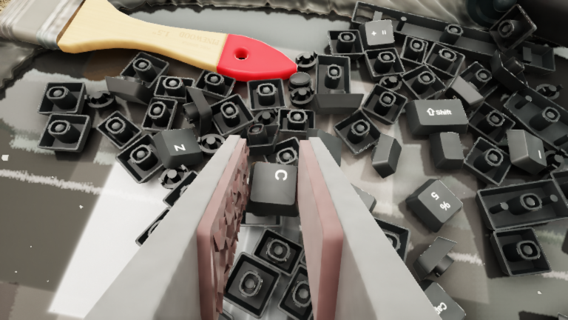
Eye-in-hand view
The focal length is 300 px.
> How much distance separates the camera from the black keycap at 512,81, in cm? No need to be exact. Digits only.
15
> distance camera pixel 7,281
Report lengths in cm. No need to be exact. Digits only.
12
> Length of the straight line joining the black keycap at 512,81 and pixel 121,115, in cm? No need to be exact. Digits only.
19
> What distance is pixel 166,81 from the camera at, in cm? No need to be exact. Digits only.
14
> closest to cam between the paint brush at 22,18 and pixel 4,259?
pixel 4,259
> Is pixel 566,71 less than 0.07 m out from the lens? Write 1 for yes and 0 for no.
0
